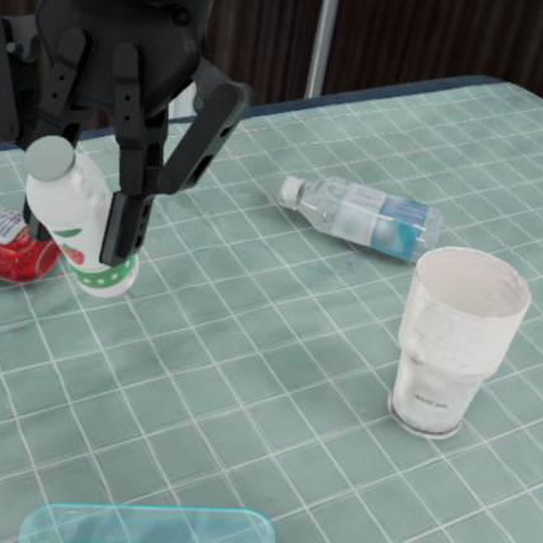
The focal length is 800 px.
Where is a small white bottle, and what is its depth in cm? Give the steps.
Pixel: (68, 208)
Opposite edges: (50, 234), (109, 197)
Apparent span = √((109 - 50)² + (234 - 197)²) = 70 px
True span ≈ 3.4 cm
Depth = focal length · true span / apparent span = 800 · 3.4 / 70 = 38.9 cm
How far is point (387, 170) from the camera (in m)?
0.918
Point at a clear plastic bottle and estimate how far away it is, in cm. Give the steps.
Pixel: (365, 206)
Opposite edges: (297, 194), (438, 239)
Apparent span = √((438 - 297)² + (239 - 194)²) = 148 px
True span ≈ 14.1 cm
Depth = focal length · true span / apparent span = 800 · 14.1 / 148 = 76.2 cm
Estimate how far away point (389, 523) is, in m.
0.538
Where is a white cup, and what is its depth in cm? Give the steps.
Pixel: (438, 360)
Opposite edges: (403, 427), (487, 254)
Apparent span = √((487 - 403)² + (427 - 254)²) = 192 px
True span ≈ 14.4 cm
Depth = focal length · true span / apparent span = 800 · 14.4 / 192 = 60.0 cm
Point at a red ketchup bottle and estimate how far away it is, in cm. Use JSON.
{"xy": [10, 249], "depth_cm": 65.4}
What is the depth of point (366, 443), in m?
0.591
